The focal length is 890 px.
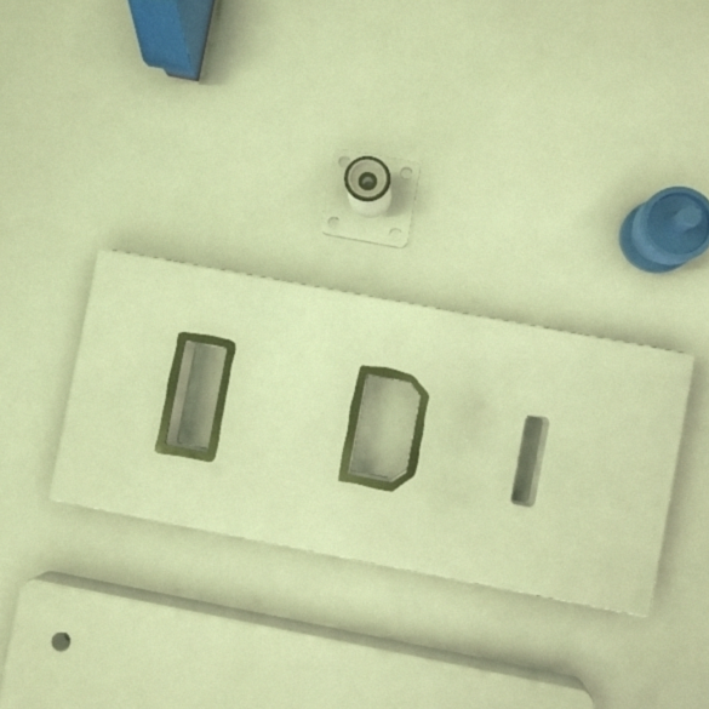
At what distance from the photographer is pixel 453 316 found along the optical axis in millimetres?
170

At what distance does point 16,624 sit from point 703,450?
137mm

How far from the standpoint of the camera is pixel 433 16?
183 millimetres

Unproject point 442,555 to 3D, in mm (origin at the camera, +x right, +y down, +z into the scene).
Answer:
(17, 38, 167)

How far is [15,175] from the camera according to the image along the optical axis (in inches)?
7.30

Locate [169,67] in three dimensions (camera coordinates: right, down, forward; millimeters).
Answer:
(-36, -56, 174)

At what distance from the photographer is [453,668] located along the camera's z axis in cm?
16.6

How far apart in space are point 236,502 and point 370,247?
0.06 m

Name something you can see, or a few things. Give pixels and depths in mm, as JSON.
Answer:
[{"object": "small round blue connector", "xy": [669, 223], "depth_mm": 162}]

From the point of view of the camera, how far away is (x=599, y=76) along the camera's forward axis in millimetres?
180

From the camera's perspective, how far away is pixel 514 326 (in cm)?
16.9

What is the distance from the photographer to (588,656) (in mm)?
173

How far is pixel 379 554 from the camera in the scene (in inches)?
6.62

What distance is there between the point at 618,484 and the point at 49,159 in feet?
0.43

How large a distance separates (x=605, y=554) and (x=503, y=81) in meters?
0.10
